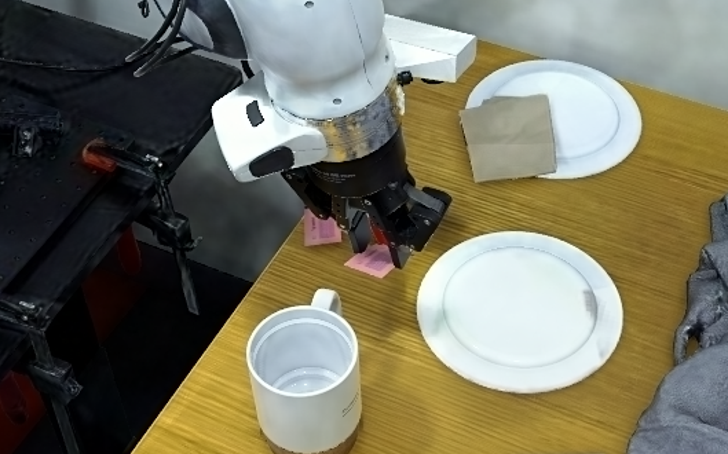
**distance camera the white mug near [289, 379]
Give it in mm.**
1032 millimeters.

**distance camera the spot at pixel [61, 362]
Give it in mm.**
1142 millimeters.

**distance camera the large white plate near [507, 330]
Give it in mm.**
1089 millimeters.

